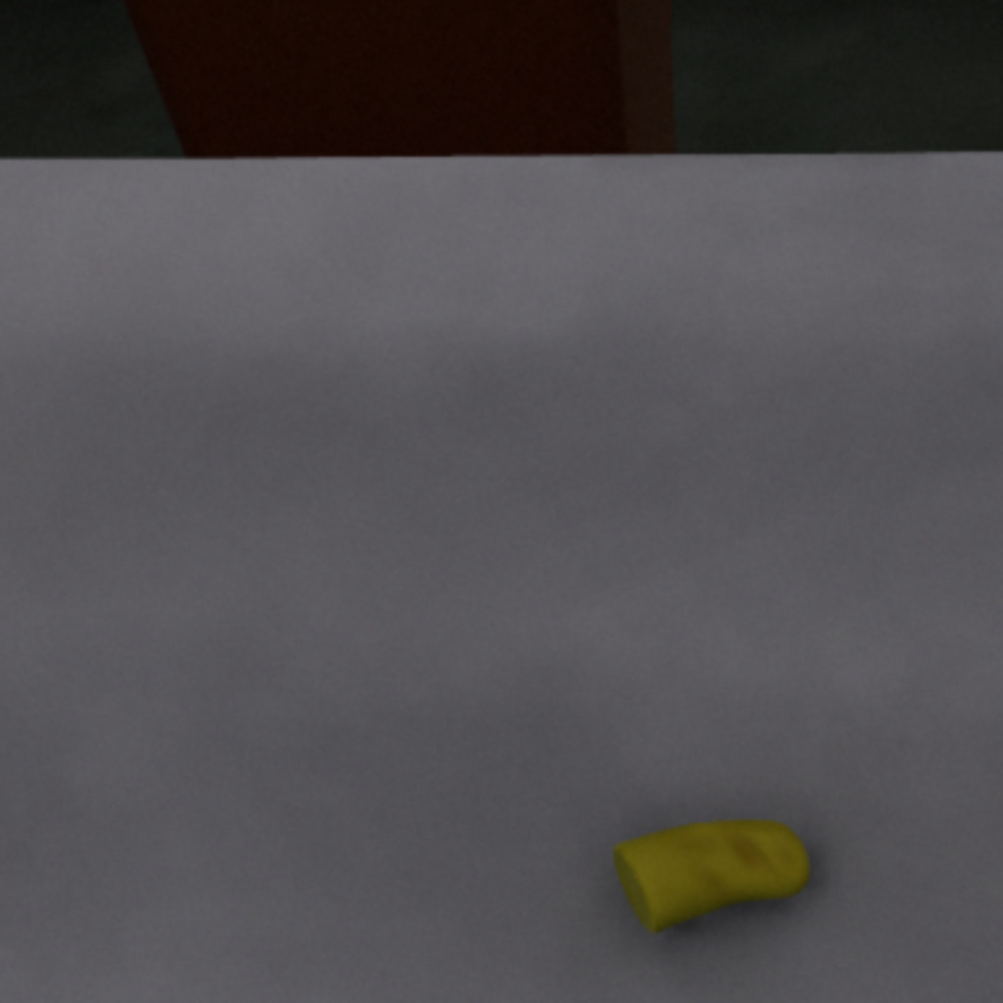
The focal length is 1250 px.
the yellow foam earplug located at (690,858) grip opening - 1.1 cm
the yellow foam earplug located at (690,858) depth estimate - 15.5 cm
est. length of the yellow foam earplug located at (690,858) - 2.3 cm
